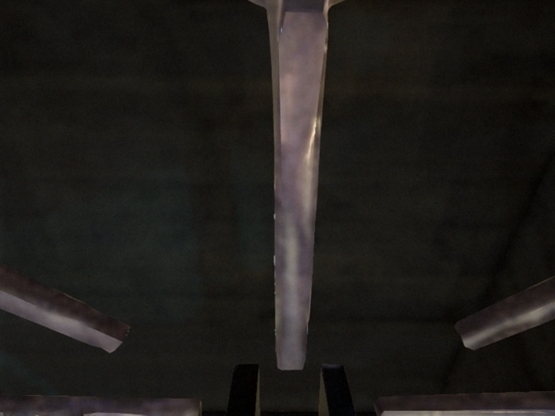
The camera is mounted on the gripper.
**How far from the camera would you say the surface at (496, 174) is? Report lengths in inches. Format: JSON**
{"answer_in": 8.7}

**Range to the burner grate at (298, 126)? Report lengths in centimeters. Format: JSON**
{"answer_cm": 6.1}

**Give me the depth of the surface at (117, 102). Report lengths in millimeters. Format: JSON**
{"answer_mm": 195}

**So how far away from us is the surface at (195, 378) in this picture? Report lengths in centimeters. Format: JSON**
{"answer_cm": 32.5}

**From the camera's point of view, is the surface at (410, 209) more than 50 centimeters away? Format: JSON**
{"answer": false}

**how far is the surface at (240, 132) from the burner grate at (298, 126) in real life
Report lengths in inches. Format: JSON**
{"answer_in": 5.8}

